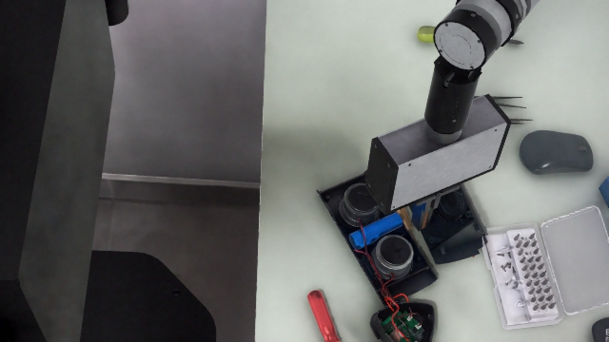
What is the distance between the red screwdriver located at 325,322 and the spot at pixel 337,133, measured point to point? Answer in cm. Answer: 26.1
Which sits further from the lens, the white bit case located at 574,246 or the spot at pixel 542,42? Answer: spot at pixel 542,42
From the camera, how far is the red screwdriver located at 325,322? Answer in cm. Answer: 100.7
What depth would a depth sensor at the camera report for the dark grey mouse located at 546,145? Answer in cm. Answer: 113.6
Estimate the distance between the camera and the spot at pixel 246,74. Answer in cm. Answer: 151.9
